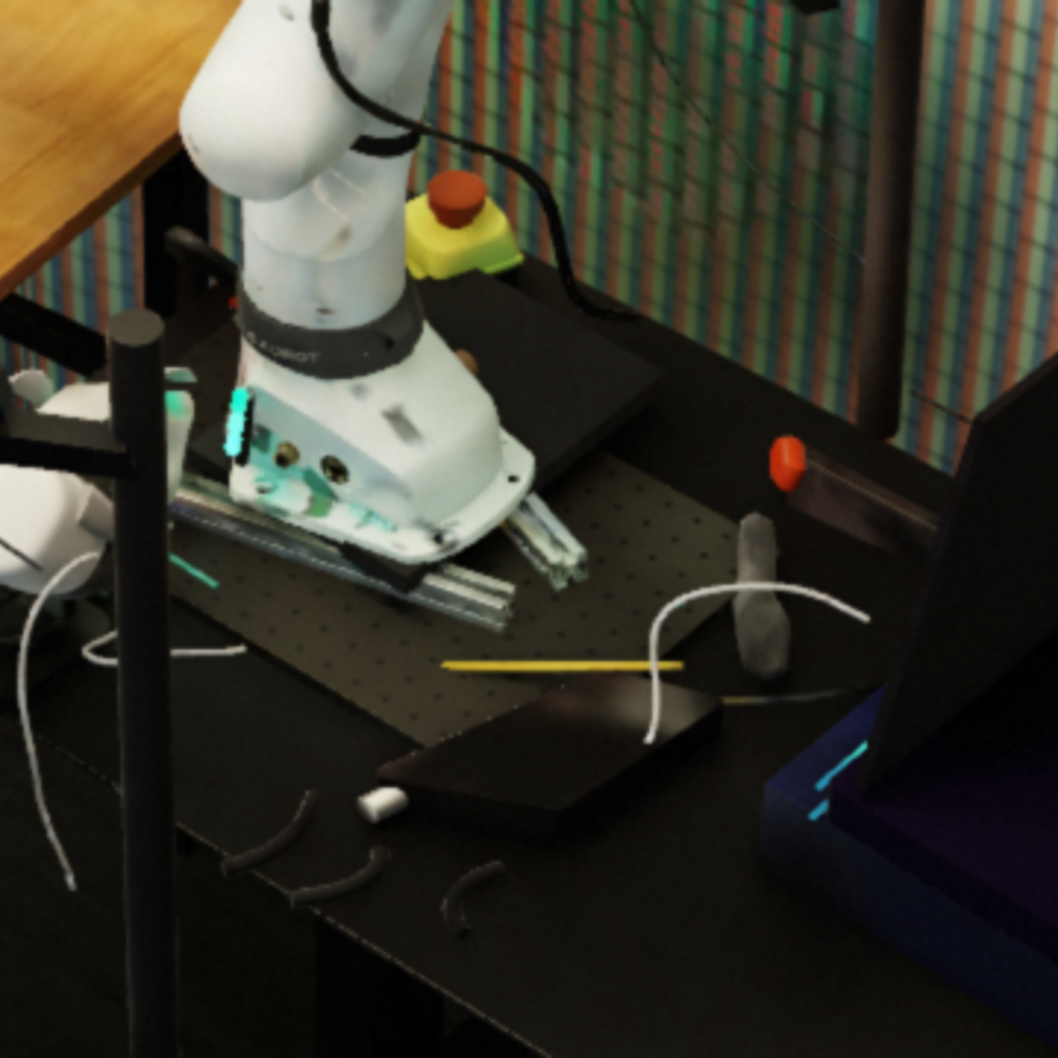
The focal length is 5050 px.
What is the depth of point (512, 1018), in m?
3.22
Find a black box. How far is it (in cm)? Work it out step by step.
Location: (477, 786)
Edges: (435, 819), (715, 696)
Apparent size = √((715 - 435)² + (819 - 696)²) = 306 px
Actual size ≈ 21.0 cm
Distance from the camera = focal length × actual size / apparent size = 5050 × 21.0 / 306 = 346.6 cm
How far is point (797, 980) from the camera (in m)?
3.24
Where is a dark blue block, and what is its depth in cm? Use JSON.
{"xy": [924, 909], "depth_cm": 321.2}
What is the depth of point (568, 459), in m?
3.55
